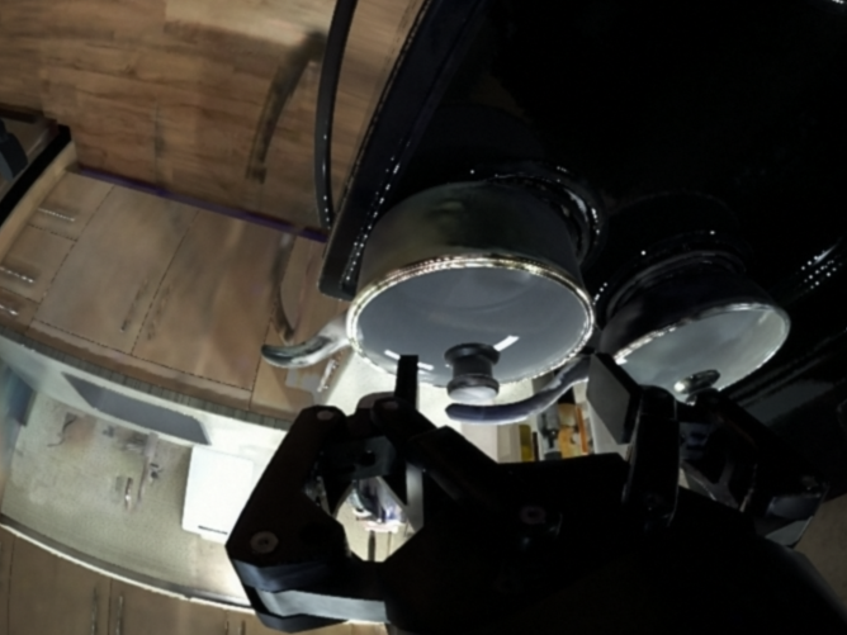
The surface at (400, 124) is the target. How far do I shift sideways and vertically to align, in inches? left by 2.0 in and up by 4.7 in
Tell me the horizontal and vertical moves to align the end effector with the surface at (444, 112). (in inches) left by 0.8 in and up by 5.1 in
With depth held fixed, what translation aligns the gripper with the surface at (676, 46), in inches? right by 5.3 in and up by 7.2 in
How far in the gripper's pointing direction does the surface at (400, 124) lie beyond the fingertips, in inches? 5.1 in
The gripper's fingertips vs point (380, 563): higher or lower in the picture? higher
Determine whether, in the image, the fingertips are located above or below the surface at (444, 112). below
